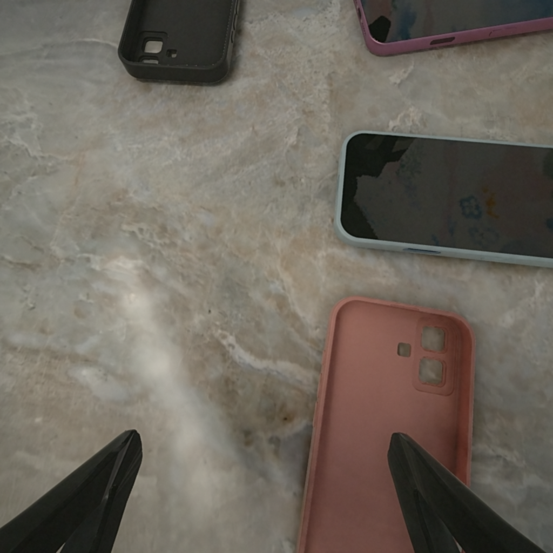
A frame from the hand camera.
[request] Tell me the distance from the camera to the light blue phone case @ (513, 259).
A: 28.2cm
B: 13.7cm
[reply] B: 13.7cm
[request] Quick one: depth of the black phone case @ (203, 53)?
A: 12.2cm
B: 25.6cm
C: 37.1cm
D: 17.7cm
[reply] D: 17.7cm
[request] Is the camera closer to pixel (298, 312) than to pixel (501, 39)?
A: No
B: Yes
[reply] B: Yes
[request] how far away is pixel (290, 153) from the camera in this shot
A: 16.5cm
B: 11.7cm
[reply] A: 16.5cm
